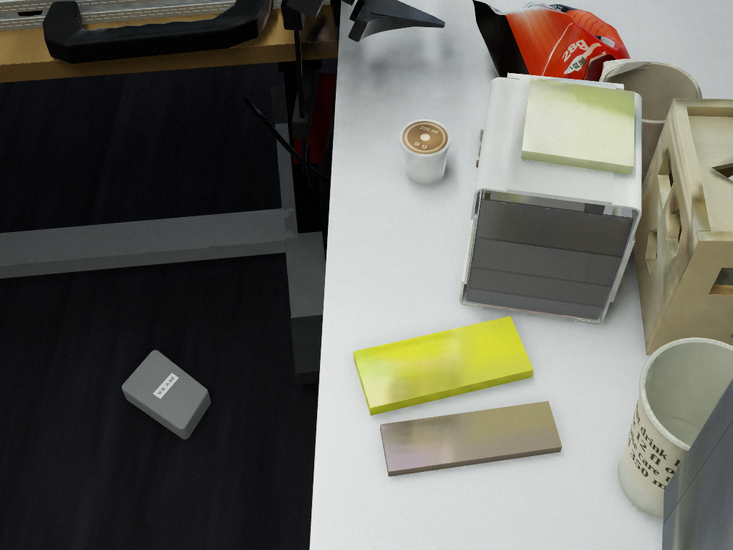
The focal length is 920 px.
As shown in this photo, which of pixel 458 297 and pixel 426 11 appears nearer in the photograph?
pixel 458 297

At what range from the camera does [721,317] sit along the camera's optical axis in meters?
0.669

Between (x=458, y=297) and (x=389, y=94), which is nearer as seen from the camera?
(x=458, y=297)

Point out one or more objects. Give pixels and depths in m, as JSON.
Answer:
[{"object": "power brick", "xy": [160, 391], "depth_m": 1.524}, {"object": "small white cup", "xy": [432, 139], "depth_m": 0.796}, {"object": "white plastic container", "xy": [552, 270], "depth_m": 0.677}]

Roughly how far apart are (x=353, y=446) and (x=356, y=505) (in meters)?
0.046

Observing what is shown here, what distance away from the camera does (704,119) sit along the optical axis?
2.245ft

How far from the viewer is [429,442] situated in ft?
2.173

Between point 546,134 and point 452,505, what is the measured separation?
270 millimetres

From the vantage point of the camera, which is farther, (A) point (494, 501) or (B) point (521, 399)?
(B) point (521, 399)

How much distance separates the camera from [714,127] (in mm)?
679

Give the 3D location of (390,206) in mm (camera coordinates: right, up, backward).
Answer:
(21, 60, -810)

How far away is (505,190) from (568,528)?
237mm

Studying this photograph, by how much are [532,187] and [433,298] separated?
154 mm

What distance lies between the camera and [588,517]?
63.7 centimetres

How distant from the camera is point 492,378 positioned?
68.9 cm

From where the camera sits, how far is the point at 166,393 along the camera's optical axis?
59.90 inches

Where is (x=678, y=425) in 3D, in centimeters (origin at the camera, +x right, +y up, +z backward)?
(22.1, -10.7, -65.0)

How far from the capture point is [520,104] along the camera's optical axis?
0.683 m
